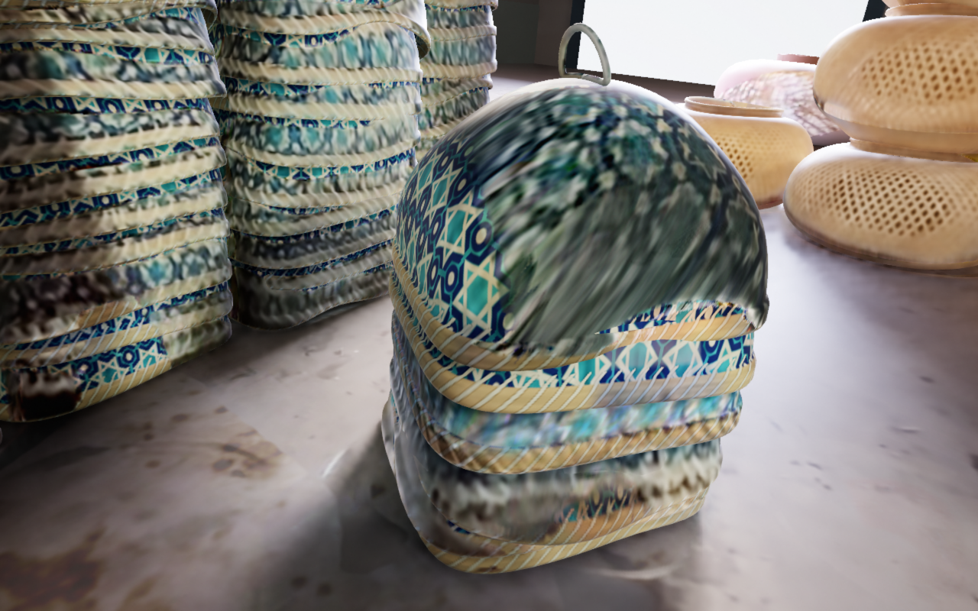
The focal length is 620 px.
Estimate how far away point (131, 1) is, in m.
0.462
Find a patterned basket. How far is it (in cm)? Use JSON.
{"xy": [513, 278], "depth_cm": 30.6}
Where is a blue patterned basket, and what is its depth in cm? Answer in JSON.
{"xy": [574, 390], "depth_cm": 32.9}
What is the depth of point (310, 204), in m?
0.615
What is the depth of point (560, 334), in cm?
31.7
